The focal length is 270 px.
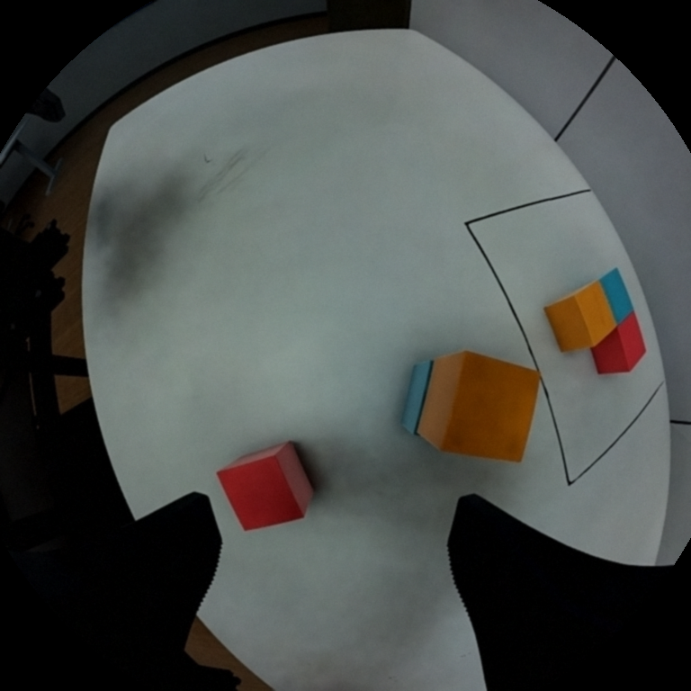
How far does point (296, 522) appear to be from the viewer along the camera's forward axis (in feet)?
0.540

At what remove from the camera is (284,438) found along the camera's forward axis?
173 mm

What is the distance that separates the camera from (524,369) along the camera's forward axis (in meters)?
0.096

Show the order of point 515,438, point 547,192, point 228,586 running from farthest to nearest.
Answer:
1. point 547,192
2. point 228,586
3. point 515,438

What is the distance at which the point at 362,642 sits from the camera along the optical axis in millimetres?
144

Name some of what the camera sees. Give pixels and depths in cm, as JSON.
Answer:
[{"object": "orange block", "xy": [481, 409], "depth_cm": 9.5}, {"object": "red block", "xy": [255, 489], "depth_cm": 13.1}, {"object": "blue block", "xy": [414, 397], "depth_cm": 15.3}]

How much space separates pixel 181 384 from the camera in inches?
7.05

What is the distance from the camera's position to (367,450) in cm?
17.1

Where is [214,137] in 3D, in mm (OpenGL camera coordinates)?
(-143, 228, -212)

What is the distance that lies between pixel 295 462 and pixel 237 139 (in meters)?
0.303

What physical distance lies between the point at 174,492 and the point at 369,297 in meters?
0.217

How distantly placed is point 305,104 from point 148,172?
0.640 feet

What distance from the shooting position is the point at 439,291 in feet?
0.602

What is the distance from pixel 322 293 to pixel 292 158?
5.41 inches

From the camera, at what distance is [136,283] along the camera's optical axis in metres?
0.191

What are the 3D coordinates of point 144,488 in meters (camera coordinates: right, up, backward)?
(-0.175, -0.124, -0.168)

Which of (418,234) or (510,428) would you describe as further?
(418,234)
